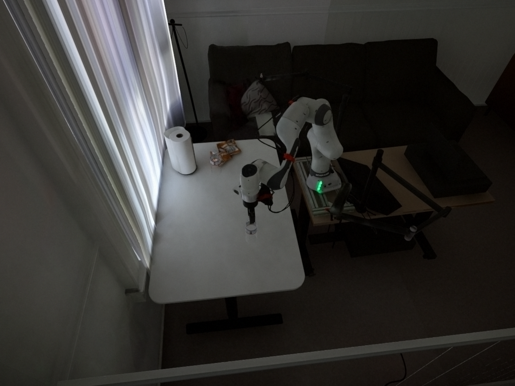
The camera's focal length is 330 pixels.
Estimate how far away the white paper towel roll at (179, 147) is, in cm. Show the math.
Physical size ≈ 31.2 cm
Endpoints: (175, 126), (186, 174)
Apparent size = sqrt((186 - 175)^2 + (174 - 126)^2) = 49 px
Distance = focal length * physical size / apparent size = 330 * 31.2 / 49 = 210.1 cm
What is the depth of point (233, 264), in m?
1.729
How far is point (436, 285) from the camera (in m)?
2.457
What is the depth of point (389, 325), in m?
2.257
